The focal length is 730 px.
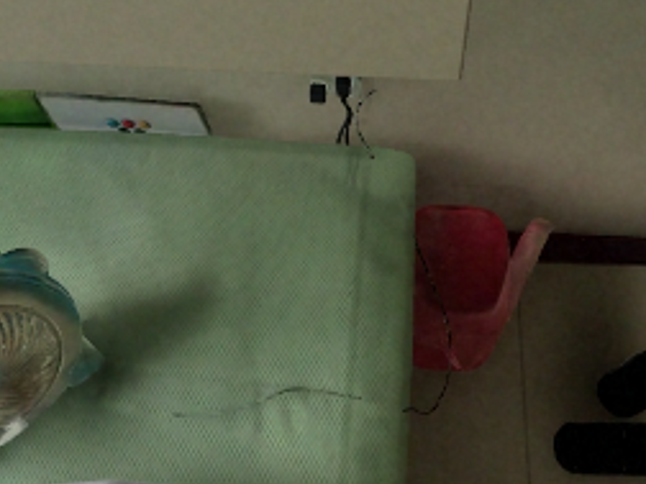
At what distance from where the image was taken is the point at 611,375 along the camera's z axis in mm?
1364

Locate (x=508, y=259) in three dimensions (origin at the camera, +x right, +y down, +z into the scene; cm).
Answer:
(33.1, 3.1, 125.2)

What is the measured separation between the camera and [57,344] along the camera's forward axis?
909mm

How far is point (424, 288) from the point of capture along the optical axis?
1185 mm

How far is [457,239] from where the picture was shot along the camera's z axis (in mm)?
1222

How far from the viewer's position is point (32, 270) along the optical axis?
2.866 feet

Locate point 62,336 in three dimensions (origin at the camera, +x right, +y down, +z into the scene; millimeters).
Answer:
(-303, 111, 910)

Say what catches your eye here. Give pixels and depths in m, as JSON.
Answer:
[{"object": "green box", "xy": [8, 101], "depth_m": 1.201}]

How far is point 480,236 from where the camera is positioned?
4.012 feet

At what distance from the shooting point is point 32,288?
0.853m

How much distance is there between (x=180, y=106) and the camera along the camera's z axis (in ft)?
3.799

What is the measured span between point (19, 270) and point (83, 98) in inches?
16.18

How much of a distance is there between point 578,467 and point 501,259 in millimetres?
418
